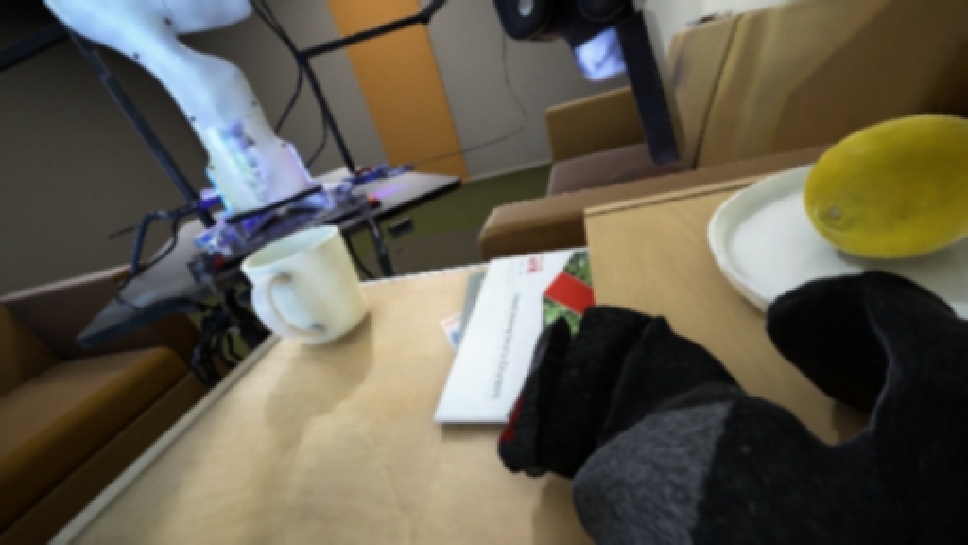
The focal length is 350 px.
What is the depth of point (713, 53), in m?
1.095
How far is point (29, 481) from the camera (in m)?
0.836
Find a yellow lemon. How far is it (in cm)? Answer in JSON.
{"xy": [864, 175], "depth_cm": 17.2}
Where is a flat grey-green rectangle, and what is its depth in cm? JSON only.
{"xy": [475, 279], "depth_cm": 38.3}
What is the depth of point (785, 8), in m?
0.757
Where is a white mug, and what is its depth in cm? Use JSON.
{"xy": [324, 296], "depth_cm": 33.0}
